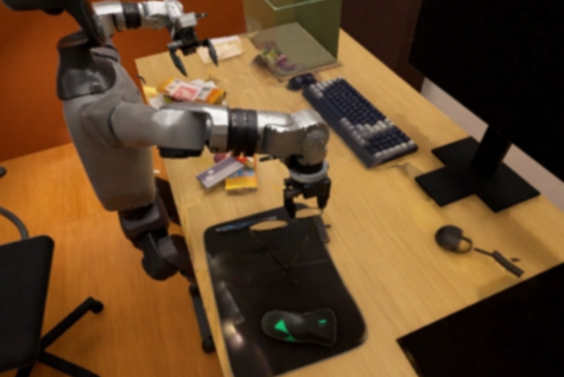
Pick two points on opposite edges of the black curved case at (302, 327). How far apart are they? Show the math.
Real span ≈ 13.0 cm
Edge pixels: (262, 327), (336, 327)
Apparent span = 336 − 262 = 74 px
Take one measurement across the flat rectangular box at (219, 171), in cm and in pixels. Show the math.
Real span ≈ 11.0 cm
Edge pixels: (201, 183), (237, 161)
Apparent span = √((237 − 201)² + (183 − 161)²) = 42 px
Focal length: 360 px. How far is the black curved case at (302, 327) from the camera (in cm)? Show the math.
Depth = focal length × real span / apparent span = 360 × 13.0 / 74 = 63.2 cm
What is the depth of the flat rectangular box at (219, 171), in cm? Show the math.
Depth = focal length × real span / apparent span = 360 × 11.0 / 42 = 94.3 cm
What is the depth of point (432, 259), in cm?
73.3
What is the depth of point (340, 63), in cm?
124.2
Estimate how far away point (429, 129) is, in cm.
99.9
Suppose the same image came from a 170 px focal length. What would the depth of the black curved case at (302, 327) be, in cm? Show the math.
Depth = focal length × real span / apparent span = 170 × 13.0 / 74 = 29.9 cm
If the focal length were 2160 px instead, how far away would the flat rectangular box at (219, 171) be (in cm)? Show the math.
Depth = focal length × real span / apparent span = 2160 × 11.0 / 42 = 565.7 cm
